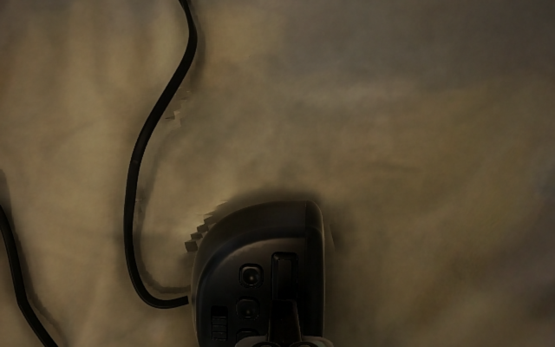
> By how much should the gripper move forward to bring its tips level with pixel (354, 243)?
3.8 centimetres
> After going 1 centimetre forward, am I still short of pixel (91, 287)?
Yep
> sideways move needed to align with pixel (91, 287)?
10.0 centimetres left
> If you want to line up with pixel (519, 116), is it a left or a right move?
Right
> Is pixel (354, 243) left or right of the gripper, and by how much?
3.8 centimetres right
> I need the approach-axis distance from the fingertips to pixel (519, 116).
2.6 centimetres
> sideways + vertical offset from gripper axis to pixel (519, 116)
11.4 centimetres right / 9.0 centimetres up
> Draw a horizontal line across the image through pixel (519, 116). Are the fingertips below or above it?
Below
